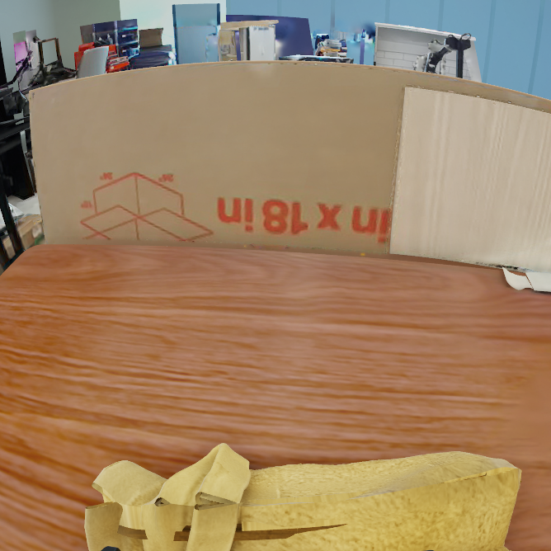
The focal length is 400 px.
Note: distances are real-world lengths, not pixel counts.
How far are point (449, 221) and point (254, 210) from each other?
17.6 cm

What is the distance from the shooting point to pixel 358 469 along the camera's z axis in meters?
0.162

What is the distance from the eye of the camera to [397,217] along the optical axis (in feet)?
1.124

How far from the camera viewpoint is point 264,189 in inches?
13.93

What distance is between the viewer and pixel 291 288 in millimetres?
307

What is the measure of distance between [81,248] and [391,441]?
13.05 inches

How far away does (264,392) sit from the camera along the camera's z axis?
0.226m

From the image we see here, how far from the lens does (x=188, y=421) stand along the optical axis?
0.209 metres

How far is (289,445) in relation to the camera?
0.196 m

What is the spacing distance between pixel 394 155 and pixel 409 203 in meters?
0.044

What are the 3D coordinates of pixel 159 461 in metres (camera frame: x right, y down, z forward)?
(-0.061, 0.096, 0.188)

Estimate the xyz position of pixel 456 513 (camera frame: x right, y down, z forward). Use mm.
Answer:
(70, 90, 124)

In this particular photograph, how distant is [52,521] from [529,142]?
0.436 metres

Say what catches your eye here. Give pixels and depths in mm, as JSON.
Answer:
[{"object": "light wood grain board", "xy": [536, 170], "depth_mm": 298}, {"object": "white tape", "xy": [541, 280], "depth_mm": 306}, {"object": "brown cardboard sheet", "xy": [150, 158], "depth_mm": 357}]

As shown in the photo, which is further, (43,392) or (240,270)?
(240,270)

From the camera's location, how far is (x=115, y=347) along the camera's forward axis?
25.7 centimetres

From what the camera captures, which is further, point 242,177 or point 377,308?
point 242,177
